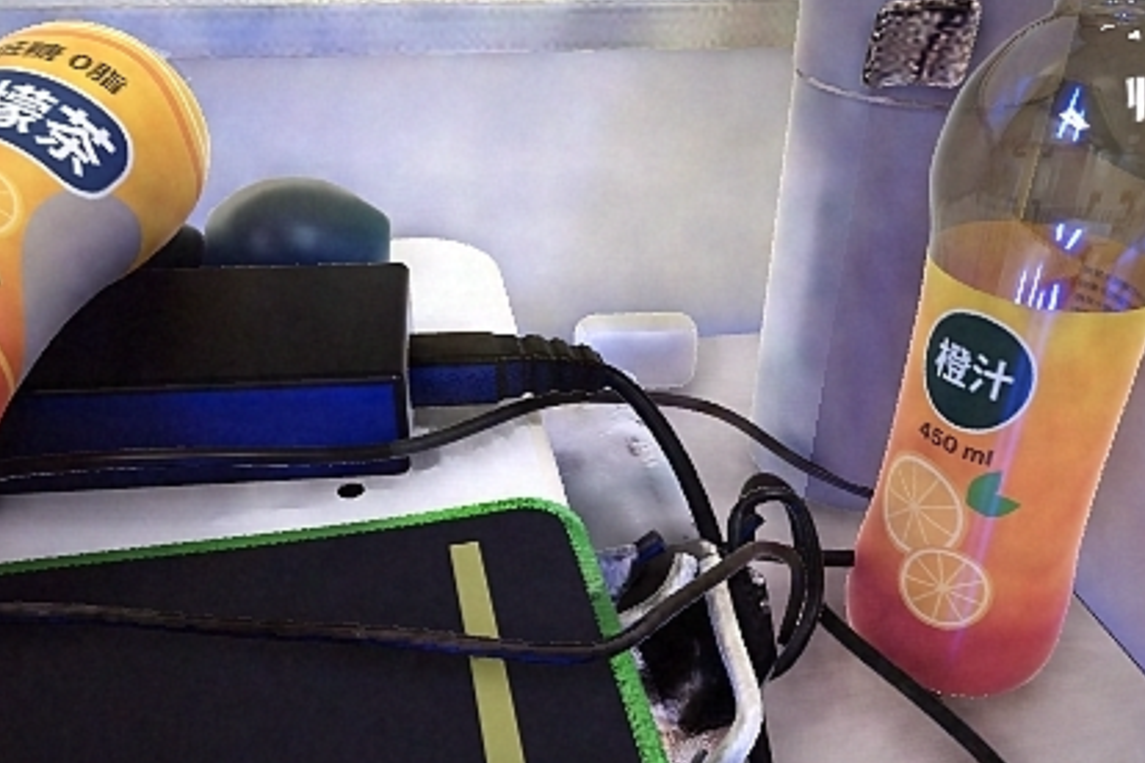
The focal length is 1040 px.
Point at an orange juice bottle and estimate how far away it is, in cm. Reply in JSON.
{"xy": [1046, 161], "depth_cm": 22.7}
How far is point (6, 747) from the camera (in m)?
0.204
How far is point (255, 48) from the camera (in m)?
0.401
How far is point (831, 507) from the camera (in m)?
0.394
